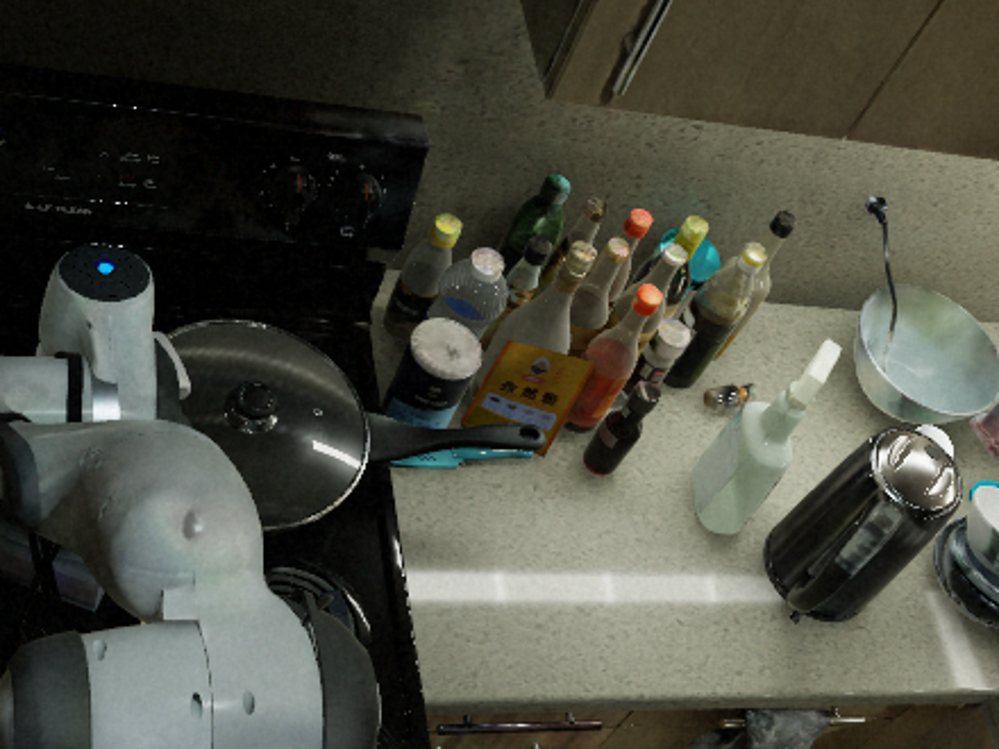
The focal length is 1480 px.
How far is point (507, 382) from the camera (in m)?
1.757
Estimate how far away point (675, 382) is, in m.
1.963
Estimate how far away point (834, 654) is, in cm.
182.0
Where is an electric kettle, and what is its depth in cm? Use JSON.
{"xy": [809, 557], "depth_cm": 178.3}
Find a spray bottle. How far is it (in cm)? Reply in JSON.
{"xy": [766, 459], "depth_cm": 174.9}
